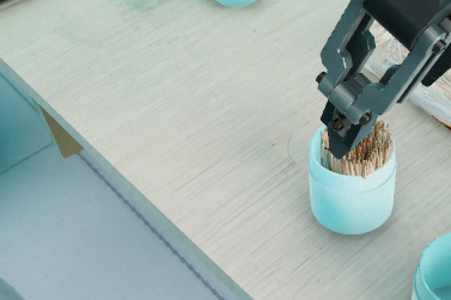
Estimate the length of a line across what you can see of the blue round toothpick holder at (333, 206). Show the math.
Real span ≈ 5.0 cm
Edge pixels: (308, 176), (394, 184)
Span in the image = √((394 − 308)² + (184 − 176)²) = 86 px
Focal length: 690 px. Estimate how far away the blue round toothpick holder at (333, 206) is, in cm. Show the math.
Depth = focal length × real span ÷ span in the image = 690 × 5.0 ÷ 86 = 40.1 cm
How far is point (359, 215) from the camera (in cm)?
40.6
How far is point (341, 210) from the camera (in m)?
0.404
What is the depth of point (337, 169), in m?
0.383
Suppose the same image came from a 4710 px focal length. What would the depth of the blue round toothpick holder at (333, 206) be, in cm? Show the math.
Depth = focal length × real span ÷ span in the image = 4710 × 5.0 ÷ 86 = 273.8 cm
